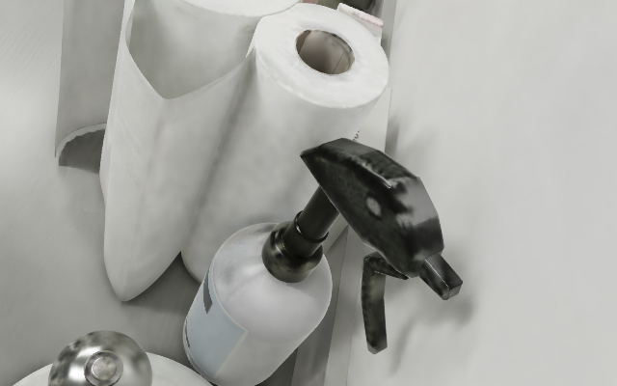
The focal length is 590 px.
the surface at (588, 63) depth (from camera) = 28.8 centimetres
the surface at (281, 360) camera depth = 48.4 centimetres
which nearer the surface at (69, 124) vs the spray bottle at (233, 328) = the spray bottle at (233, 328)
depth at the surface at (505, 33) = 39.8 centimetres
